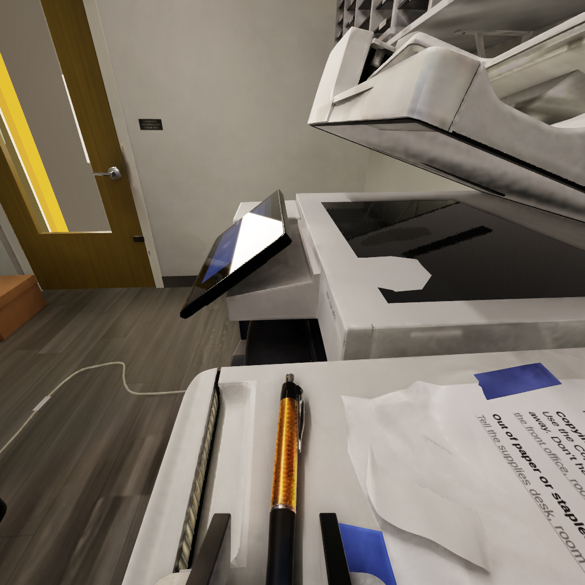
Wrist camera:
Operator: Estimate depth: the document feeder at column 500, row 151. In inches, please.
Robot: Roughly 7.2in.
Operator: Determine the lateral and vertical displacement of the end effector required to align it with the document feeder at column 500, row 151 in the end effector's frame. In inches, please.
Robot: 5.5in to the right and 7.8in up.
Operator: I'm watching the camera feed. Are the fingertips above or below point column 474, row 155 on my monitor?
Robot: Below.
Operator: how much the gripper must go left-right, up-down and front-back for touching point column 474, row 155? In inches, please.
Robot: 6.0in to the right, 8.7in up and 3.6in forward.
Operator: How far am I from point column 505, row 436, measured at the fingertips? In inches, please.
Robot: Roughly 5.7in.
